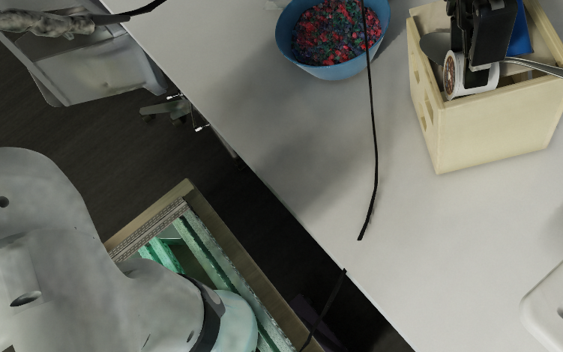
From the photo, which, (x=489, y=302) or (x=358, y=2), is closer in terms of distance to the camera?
(x=489, y=302)

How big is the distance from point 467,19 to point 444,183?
242mm

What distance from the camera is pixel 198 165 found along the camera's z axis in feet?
6.819

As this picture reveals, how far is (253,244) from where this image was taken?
1.789 metres

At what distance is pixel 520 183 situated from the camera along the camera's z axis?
0.517 metres

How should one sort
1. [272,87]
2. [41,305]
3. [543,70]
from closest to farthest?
[41,305], [543,70], [272,87]

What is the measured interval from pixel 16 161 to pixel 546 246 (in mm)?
541

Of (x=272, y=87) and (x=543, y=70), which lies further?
(x=272, y=87)

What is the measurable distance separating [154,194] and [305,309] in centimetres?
95.2

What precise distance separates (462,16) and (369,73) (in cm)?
22.2

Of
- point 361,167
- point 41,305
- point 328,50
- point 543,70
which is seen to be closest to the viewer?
point 41,305

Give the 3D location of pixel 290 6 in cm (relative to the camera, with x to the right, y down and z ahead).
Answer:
(1.6, -26.8, 70.0)

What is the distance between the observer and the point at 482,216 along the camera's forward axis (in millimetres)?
513

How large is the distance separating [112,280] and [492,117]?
0.406 m

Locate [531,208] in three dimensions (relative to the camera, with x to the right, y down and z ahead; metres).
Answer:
(0.302, 0.039, 0.499)

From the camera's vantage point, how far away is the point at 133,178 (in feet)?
7.093

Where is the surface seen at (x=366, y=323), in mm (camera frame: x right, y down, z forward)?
(306, 526, 1499)

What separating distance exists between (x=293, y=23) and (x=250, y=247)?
1.216 m

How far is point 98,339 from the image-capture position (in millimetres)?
290

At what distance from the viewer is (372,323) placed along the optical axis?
1.491m

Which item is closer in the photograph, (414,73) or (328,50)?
(414,73)

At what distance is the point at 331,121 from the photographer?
25.56 inches

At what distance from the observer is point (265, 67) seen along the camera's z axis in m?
0.744
